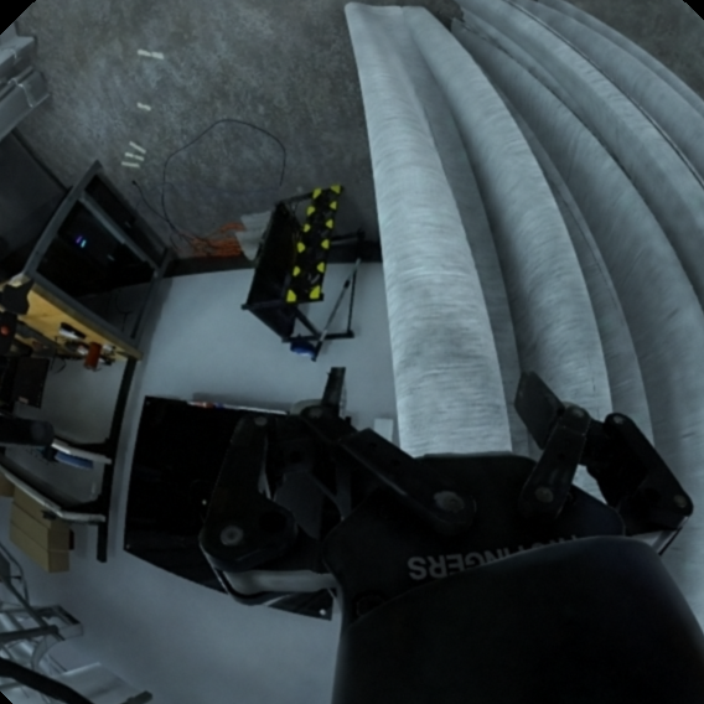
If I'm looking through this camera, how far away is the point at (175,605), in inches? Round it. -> 47 in
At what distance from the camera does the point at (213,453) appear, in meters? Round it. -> 1.44 m
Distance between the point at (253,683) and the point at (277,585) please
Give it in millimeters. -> 1802 mm
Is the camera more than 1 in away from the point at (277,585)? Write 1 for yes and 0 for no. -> 1
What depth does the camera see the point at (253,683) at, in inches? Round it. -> 38 in
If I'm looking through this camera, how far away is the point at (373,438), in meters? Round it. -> 0.09 m
